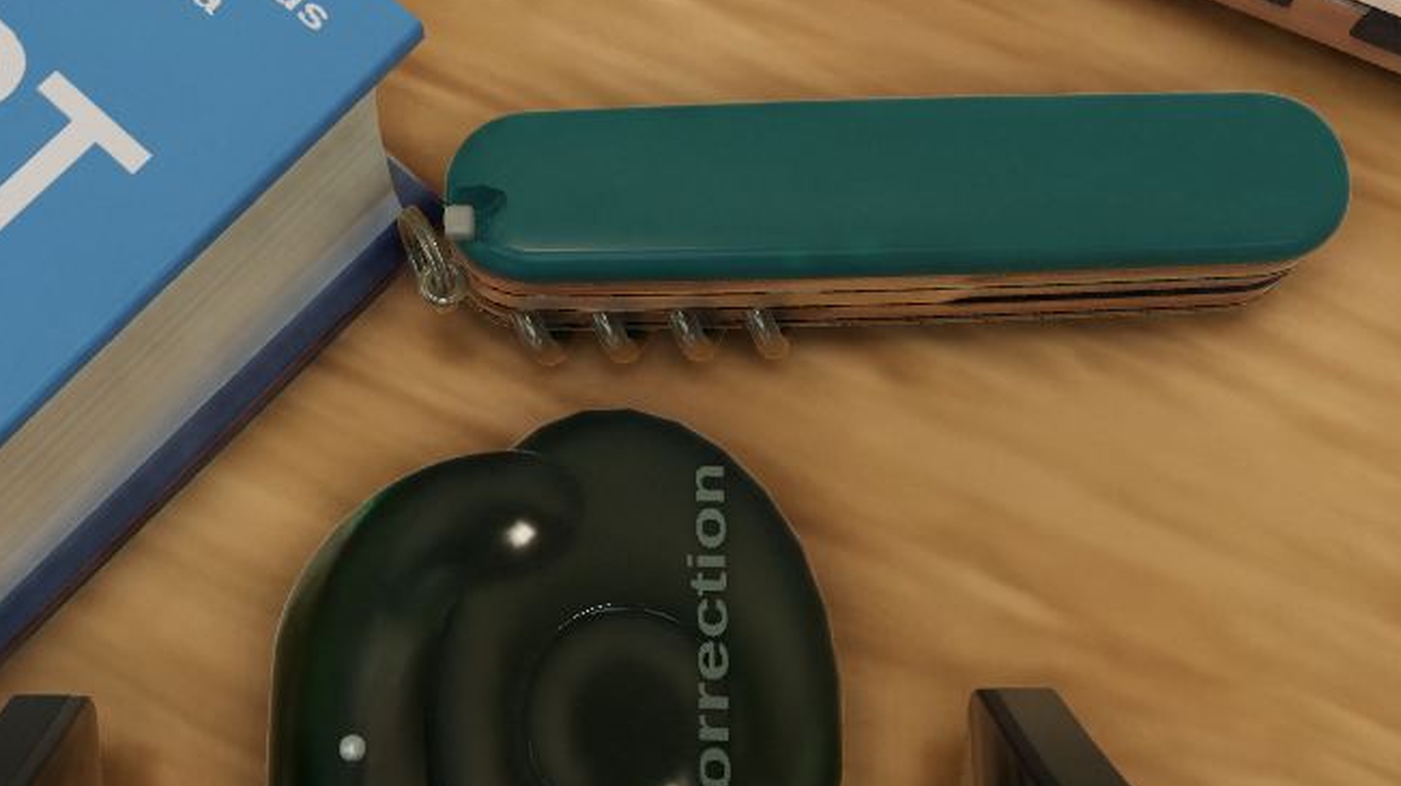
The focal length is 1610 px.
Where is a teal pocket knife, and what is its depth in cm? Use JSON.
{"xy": [613, 252], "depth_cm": 15.3}
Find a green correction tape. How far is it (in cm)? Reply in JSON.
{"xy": [619, 647], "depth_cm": 14.1}
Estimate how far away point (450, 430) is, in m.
0.168
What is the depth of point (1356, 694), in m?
0.159
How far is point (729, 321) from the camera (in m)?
0.167
